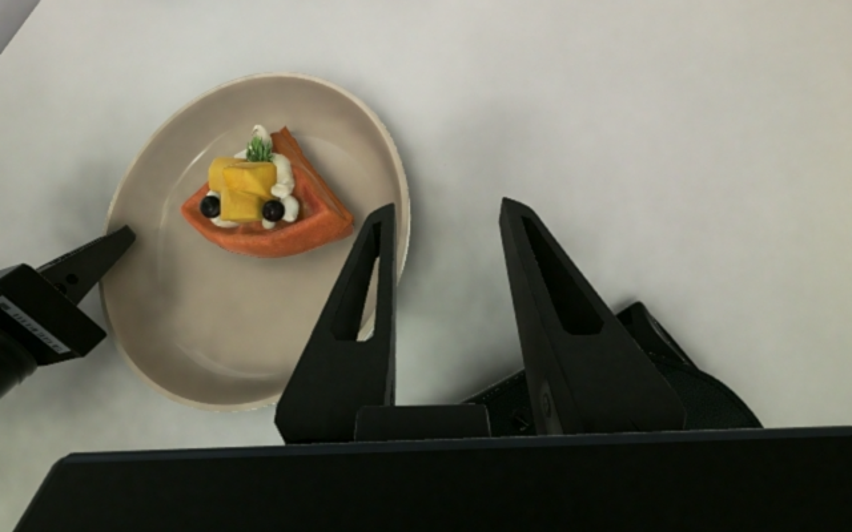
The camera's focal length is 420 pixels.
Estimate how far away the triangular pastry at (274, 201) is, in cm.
24.6
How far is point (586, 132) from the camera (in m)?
0.246
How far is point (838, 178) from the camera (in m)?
0.210
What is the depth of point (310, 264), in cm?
26.4
